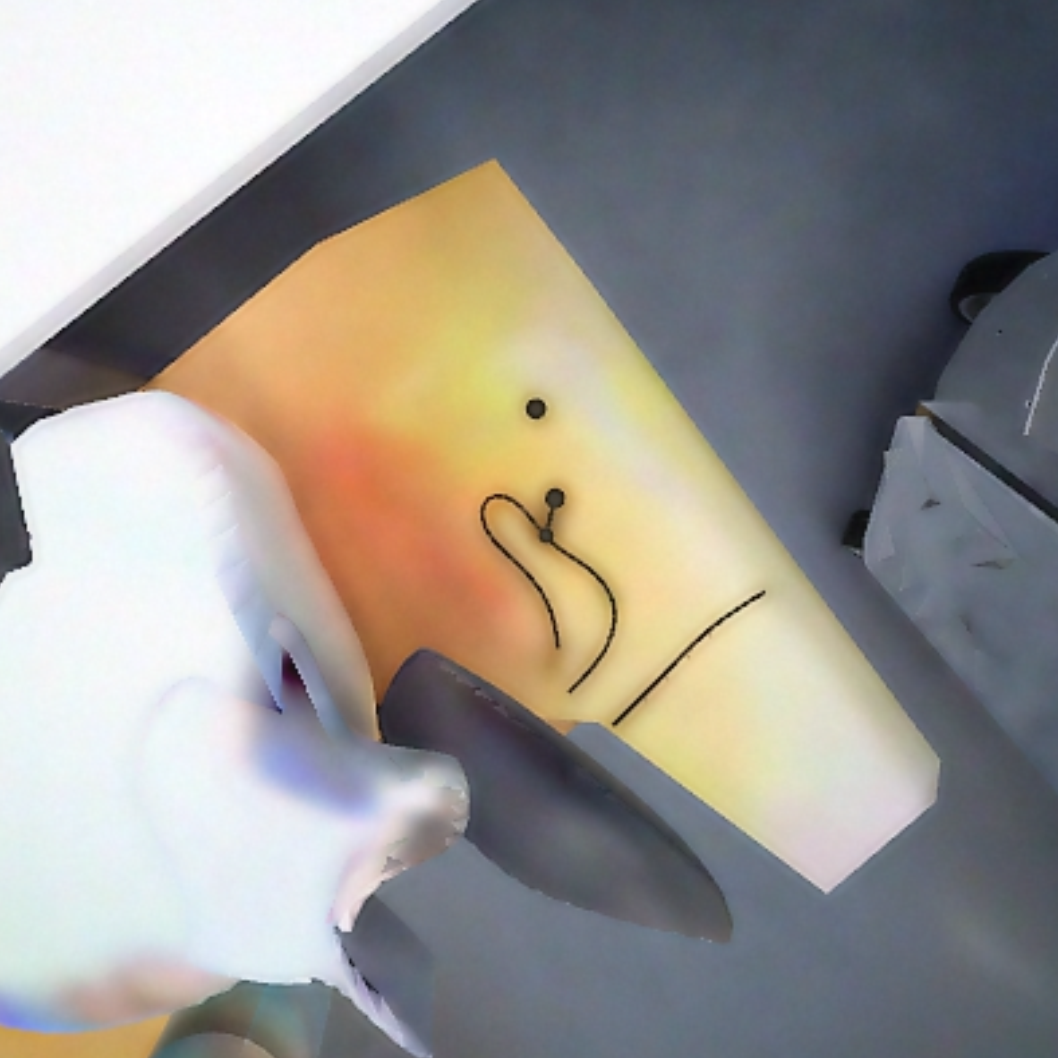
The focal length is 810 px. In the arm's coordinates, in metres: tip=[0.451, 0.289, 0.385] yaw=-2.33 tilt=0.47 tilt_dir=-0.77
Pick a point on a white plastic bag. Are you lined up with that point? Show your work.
White plastic bag: pixel (213, 831)
Spot straight below the gripper: (455, 467)
Gap right in the picture ≈ -0.066 m
Gap up in the picture ≈ -0.100 m
Picture right, in the arm's axes = (cos(yaw), sin(yaw)) = (cos(-2.33), sin(-2.33)) = (-0.688, -0.725)
Picture up, in the arm's axes = (-sin(yaw), cos(yaw)) = (0.725, -0.688)
Move = gap right × picture right + gap up × picture up = -0.066 × (-0.688, -0.725) + (-0.100) × (0.725, -0.688) = (-0.027, 0.117) m
Goal = tip + move = (0.451, 0.289) + (-0.027, 0.117) = (0.424, 0.406) m
Length of the move = √((-0.027)² + 0.117²) = 0.120 m
Lined up (within 0.02 m)? 0.120 ≥ 0.02, so no
